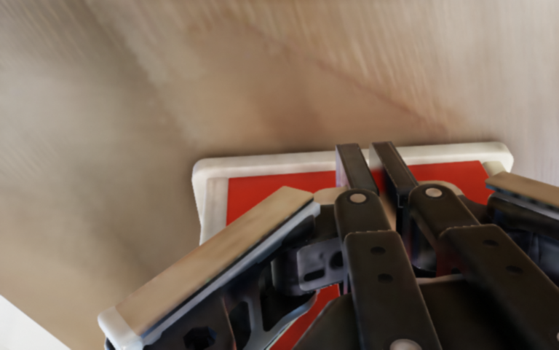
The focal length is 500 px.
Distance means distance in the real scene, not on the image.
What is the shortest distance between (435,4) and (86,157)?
161mm

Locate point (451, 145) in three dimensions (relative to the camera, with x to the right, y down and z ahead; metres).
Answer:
(0.079, -0.014, 0.227)

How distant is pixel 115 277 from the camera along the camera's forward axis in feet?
0.924

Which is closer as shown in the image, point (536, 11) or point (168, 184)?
point (536, 11)

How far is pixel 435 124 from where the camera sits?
22.2cm

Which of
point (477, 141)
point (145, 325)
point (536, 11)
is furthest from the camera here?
point (477, 141)

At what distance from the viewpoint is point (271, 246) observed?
0.363 ft

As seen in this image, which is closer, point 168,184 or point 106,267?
point 168,184

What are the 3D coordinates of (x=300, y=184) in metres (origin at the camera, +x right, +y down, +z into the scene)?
(0.009, 0.004, 0.217)

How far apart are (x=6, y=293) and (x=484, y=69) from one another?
0.916ft

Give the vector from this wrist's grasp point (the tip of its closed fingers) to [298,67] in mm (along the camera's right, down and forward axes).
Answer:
(-21, -41, 27)

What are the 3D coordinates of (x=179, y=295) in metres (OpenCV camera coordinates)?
(-0.019, 0.022, 0.092)

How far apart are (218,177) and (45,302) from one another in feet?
0.496

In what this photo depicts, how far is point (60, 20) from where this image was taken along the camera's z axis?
0.183 meters

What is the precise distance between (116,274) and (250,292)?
7.66 inches

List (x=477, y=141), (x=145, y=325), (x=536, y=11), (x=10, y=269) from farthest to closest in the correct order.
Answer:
1. (x=10, y=269)
2. (x=477, y=141)
3. (x=536, y=11)
4. (x=145, y=325)

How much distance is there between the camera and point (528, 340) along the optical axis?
0.077 m

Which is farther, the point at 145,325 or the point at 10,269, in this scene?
the point at 10,269

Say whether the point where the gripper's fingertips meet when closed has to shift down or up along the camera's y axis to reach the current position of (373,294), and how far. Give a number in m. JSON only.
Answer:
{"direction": "down", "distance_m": 0.023}

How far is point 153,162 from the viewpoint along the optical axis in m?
0.229

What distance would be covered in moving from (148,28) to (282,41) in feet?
0.167

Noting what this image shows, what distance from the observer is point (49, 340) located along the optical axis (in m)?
1.553

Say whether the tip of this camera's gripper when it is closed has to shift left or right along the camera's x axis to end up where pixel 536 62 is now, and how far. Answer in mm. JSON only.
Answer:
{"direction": "right", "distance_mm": 77}

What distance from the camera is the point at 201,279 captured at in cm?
9.6

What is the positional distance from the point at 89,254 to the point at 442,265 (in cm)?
21.1

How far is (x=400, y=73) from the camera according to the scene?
0.670 feet

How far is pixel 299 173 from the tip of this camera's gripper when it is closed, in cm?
5.3
